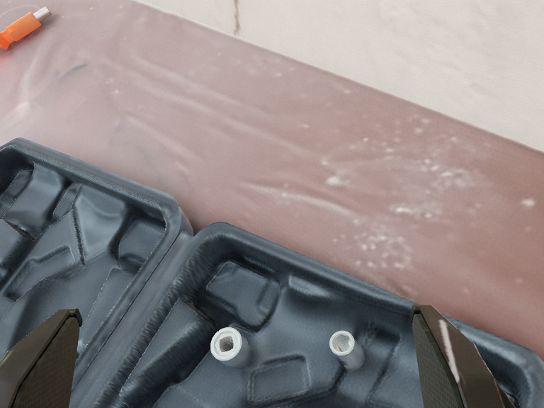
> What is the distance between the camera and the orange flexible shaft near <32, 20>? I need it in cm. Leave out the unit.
51
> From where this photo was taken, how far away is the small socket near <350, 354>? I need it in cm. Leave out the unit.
23
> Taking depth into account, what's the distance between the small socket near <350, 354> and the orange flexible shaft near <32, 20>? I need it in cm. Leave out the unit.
45
